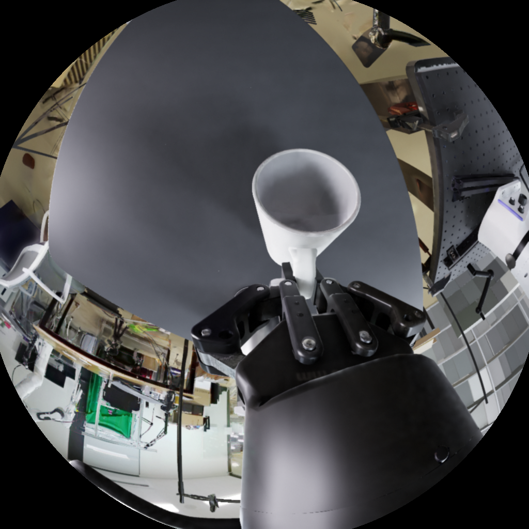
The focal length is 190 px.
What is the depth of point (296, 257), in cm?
14.3
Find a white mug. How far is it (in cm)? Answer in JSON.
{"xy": [297, 203], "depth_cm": 21.6}
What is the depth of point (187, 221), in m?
0.267
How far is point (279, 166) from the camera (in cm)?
15.4
